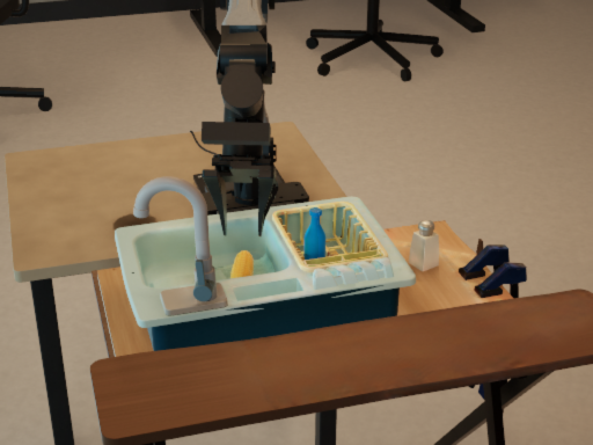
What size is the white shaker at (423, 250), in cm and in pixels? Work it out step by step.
Real size ≈ 8.1 cm
Edge pixels: (423, 220), (423, 270)
Size in the image = 270 - 220 = 50 px
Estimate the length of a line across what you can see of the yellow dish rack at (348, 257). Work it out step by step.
Real size ≈ 13.3 cm
Edge pixels: (285, 242), (370, 228)
Size in the image = √((370 - 285)² + (242 - 228)²) = 86 px
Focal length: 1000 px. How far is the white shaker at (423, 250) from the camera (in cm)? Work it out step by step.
Depth = focal length · real size / size in the image = 1000 · 8.1 / 50 = 162.0 cm
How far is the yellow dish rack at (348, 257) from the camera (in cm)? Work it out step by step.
Depth = focal length · real size / size in the image = 1000 · 13.3 / 86 = 154.7 cm
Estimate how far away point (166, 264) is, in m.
1.522
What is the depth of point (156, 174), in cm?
191.3
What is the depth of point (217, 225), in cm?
152.4
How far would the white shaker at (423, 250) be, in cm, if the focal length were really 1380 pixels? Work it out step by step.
Depth = focal length · real size / size in the image = 1380 · 8.1 / 50 = 223.6 cm
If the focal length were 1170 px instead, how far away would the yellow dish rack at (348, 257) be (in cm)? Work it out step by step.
Depth = focal length · real size / size in the image = 1170 · 13.3 / 86 = 180.9 cm
